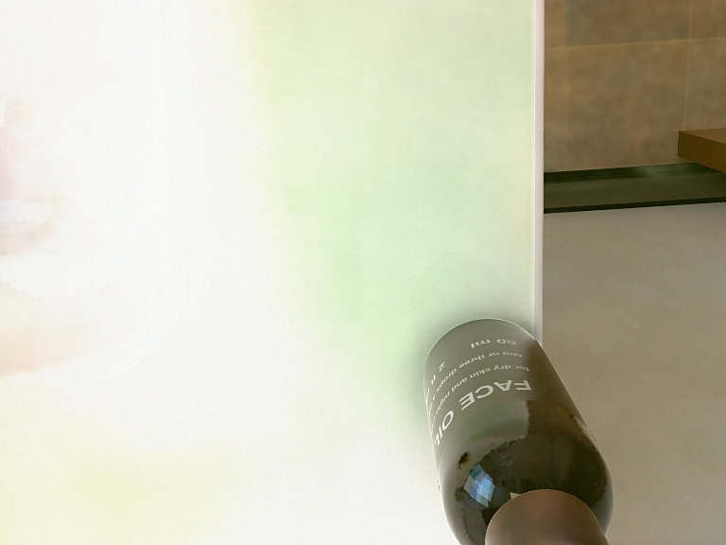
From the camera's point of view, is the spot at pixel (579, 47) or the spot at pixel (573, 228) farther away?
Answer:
the spot at pixel (579, 47)
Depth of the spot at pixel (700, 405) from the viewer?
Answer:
0.436 m
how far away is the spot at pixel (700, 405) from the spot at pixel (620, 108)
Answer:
0.718 m
